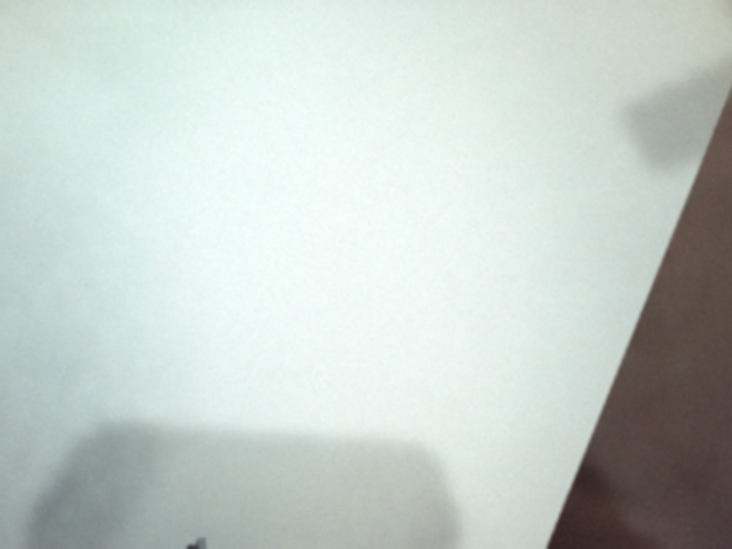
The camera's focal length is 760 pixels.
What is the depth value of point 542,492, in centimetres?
15.5 cm
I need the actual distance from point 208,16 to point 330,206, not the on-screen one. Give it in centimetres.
6.1 cm
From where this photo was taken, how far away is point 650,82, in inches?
7.4 in
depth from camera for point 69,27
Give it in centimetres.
18.9 cm
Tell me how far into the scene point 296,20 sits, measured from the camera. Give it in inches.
7.5 in
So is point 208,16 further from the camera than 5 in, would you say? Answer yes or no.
yes
